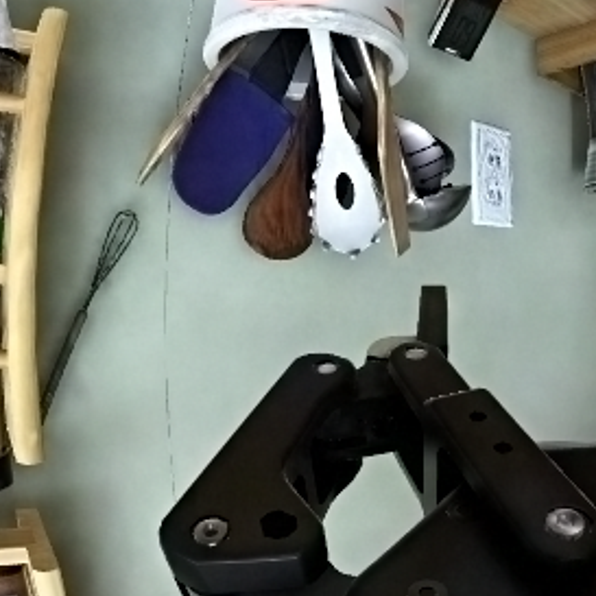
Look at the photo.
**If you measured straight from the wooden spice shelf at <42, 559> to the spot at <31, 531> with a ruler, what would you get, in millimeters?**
42 mm.

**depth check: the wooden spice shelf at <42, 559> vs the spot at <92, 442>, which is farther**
The spot at <92, 442>.

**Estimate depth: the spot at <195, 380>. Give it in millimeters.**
420 mm.

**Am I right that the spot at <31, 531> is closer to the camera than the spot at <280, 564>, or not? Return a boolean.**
False

